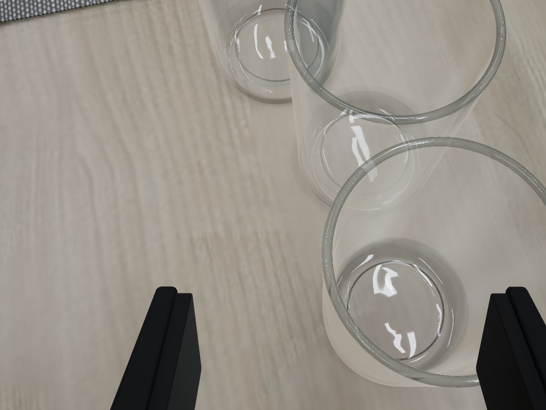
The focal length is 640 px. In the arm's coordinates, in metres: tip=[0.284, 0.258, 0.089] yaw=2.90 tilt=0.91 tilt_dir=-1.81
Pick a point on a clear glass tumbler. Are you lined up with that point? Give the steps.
Clear glass tumbler: at (417, 14)
Where the gripper would land if lowered vertically: (323, 366)
Offset right in the picture: about 0.032 m
Offset up in the picture: about 0.113 m
Picture right, in the arm's axes = (cos(yaw), sin(yaw)) = (cos(2.90), sin(2.90)) = (-0.971, 0.239)
Picture up, in the arm's axes = (-sin(yaw), cos(yaw)) = (-0.239, -0.971)
Move = offset right * picture right + offset up * picture up = 0.032 * (-0.971, 0.239) + 0.113 * (-0.239, -0.971) = (-0.058, -0.102) m
Goal = tip + move = (0.284, 0.258) + (-0.058, -0.102) = (0.226, 0.156) m
Distance to move = sqrt((-0.058)^2 + (-0.102)^2) = 0.117 m
Lined up (within 0.02 m)? 0.117 >= 0.02, so no
